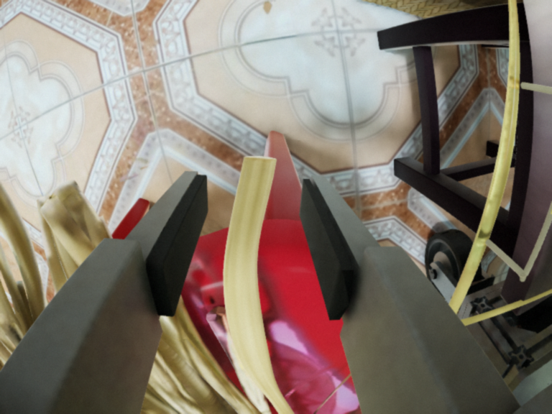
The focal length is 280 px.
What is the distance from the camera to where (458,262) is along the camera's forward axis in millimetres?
403

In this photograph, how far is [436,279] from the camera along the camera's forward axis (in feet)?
1.506

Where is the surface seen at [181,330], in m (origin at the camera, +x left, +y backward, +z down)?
(0.048, -0.127, 0.062)

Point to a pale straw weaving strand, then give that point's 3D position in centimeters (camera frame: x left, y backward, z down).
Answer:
[258,366], at (1.0, -14.4, 9.2)

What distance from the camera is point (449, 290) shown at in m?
0.413

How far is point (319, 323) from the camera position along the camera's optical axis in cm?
16.3

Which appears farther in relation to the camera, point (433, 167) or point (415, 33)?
point (433, 167)

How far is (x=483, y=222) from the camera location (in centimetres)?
12.8

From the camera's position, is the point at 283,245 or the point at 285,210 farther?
the point at 285,210

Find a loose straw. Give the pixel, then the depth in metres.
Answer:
[190,353], 0.131 metres

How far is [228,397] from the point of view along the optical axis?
0.511 ft

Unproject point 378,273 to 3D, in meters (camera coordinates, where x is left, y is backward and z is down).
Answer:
(-0.014, -0.036, 0.009)

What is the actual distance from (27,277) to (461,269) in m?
0.534

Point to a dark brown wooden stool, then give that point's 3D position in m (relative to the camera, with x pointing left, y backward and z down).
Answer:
(442, 182), at (-0.220, -0.327, -0.032)

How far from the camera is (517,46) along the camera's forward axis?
8.5 centimetres

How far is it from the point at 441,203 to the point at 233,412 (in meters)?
0.336

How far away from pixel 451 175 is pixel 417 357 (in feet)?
1.374

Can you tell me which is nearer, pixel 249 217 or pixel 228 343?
pixel 249 217

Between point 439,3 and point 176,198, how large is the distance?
414 millimetres

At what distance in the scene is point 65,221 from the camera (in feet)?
0.300
